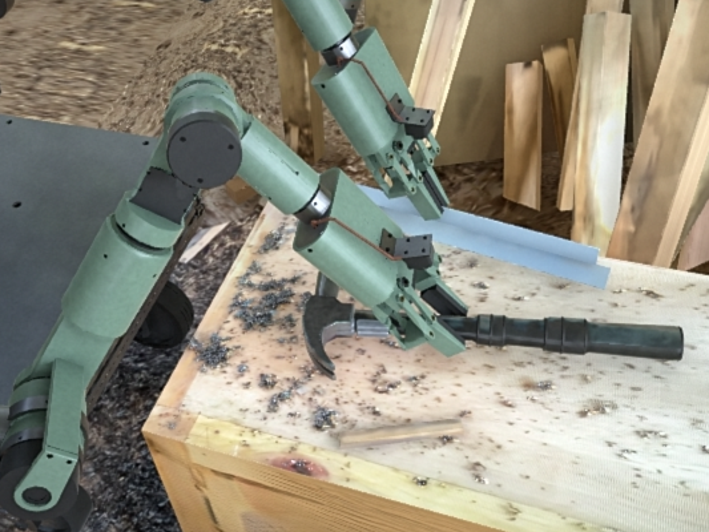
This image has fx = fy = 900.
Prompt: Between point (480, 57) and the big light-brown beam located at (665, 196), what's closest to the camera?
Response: The big light-brown beam located at (665, 196).

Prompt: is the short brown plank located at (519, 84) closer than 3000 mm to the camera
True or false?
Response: True.

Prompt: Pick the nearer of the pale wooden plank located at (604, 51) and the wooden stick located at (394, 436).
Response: The wooden stick.

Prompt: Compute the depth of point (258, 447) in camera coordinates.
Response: About 845 mm.

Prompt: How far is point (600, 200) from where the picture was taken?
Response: About 1459 mm.

